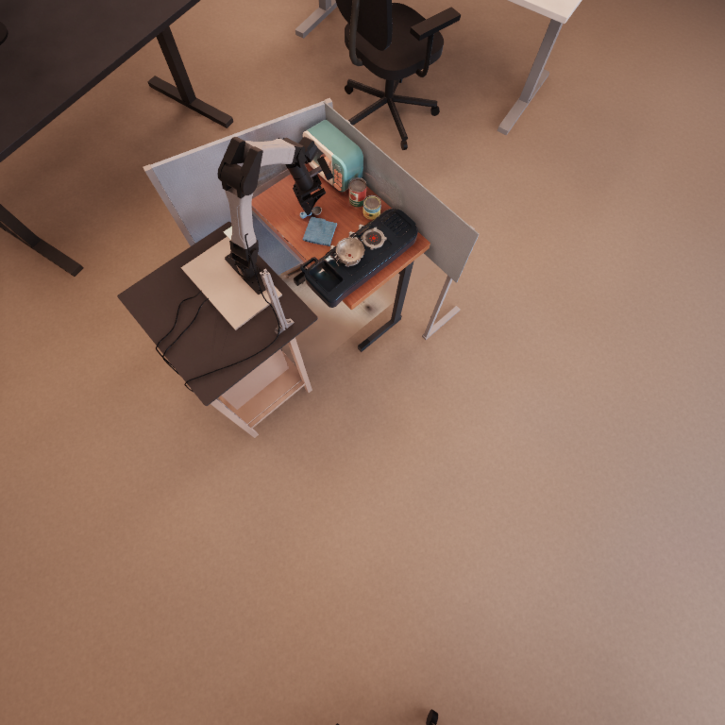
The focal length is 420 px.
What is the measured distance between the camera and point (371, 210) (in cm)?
154.0

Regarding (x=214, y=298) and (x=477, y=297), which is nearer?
(x=214, y=298)

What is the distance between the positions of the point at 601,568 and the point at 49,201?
11.407ft

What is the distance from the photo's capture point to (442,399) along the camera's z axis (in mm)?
2099

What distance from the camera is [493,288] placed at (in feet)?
7.616

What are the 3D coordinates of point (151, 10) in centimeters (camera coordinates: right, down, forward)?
(-97.5, -162.4, 193.8)

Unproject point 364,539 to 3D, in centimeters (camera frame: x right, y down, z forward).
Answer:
(1.1, 79.0, 187.3)

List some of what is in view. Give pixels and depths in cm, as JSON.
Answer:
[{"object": "blue rag", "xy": [317, 236], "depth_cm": 154.5}, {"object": "silver metal wok", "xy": [356, 249], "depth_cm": 148.1}, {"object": "black stove", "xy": [329, 282], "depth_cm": 147.5}]

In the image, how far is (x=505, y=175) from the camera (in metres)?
2.594

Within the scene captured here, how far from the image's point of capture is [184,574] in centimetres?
180.9

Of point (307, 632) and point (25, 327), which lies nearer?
point (307, 632)

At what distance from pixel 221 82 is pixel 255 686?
3400 mm

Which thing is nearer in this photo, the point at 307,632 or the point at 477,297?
the point at 307,632

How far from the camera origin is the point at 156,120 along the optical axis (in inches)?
105.36

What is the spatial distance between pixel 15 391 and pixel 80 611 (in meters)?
1.086

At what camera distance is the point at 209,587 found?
70.63 inches

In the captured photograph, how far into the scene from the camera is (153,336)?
55.62 inches

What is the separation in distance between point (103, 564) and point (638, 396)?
2636 mm
